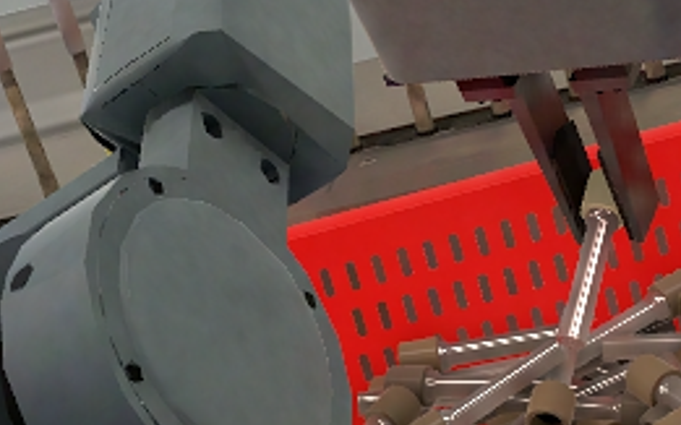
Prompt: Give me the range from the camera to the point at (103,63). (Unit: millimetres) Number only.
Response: 283

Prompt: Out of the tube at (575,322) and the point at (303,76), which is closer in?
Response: point at (303,76)

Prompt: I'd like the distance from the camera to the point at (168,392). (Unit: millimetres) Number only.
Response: 223

